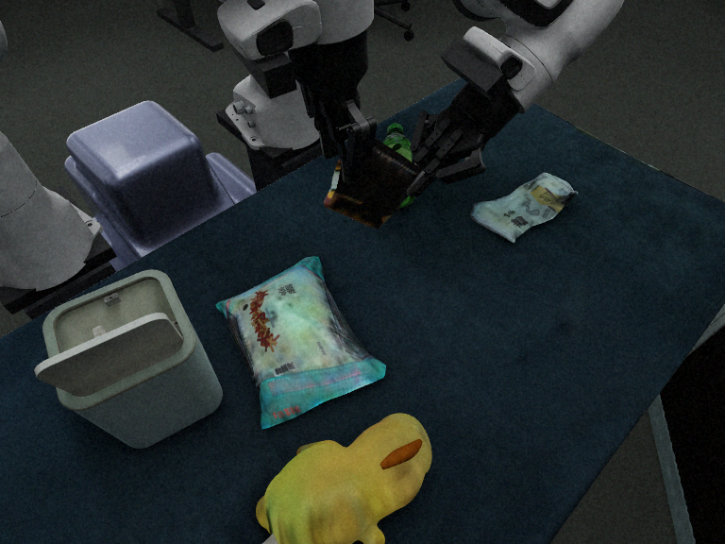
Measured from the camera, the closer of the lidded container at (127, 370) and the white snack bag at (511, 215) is the lidded container.
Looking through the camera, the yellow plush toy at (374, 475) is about 49.7 cm away.
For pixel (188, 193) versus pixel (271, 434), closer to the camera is pixel (271, 434).
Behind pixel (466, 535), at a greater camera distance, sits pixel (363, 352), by 10.7 cm.
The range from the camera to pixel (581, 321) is 71.9 cm.
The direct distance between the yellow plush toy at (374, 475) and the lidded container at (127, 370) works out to 28.4 cm.
